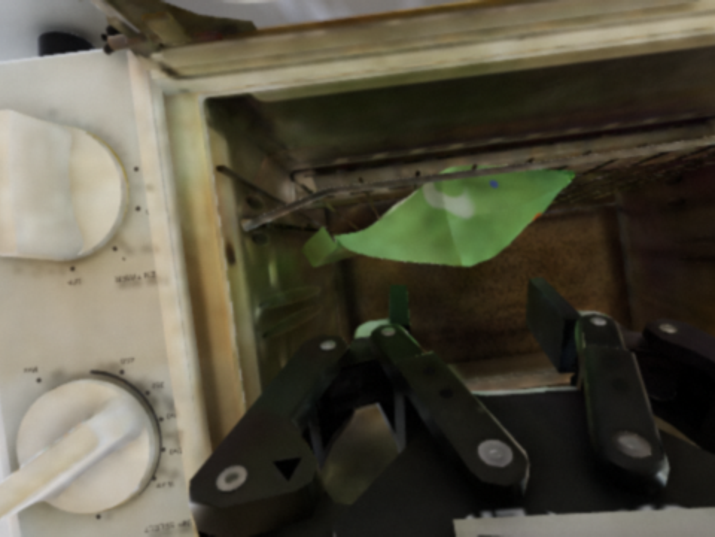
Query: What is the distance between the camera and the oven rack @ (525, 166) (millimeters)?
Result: 131mm
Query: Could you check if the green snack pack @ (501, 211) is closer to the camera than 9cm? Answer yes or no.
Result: no
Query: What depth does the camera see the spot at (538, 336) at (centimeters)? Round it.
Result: 15cm
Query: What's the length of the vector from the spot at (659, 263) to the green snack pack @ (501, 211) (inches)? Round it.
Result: 9in
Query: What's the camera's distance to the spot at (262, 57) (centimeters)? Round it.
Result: 12cm
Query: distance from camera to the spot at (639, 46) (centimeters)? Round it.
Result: 12cm
